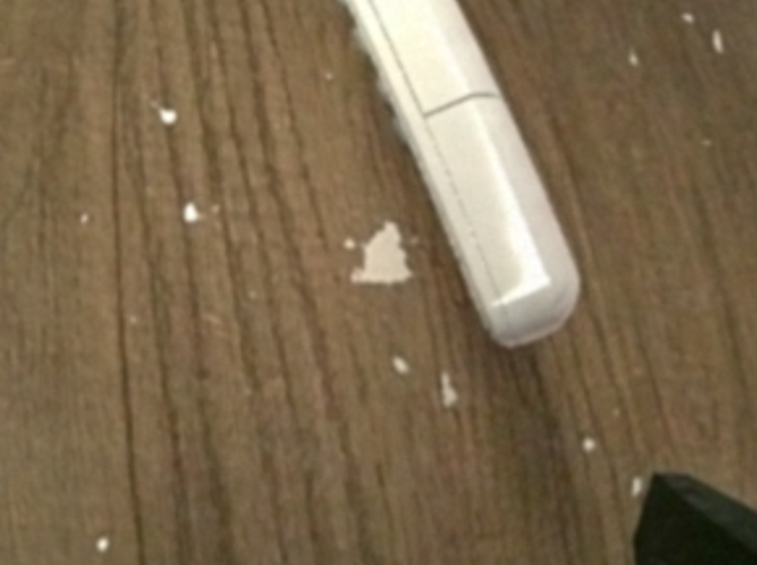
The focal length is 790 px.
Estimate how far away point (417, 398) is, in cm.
22.4
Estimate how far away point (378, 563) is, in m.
0.204
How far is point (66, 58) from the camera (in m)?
0.229
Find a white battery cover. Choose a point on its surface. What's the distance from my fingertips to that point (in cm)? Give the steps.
Where the fingertips would meet: pixel (311, 528), depth ≈ 9.7 cm
White battery cover: pixel (488, 142), depth ≈ 11.3 cm
Ahead = object depth − fingertip depth = 11.3 − 9.7 = 1.6 cm
Right of the fingertips ≈ 2.6 cm
Down from the fingertips ≈ -5.2 cm
Distance = √(ahead² + right² + down²) = √(1.6² + 2.6² + (-5.2)²) = 6.0 cm
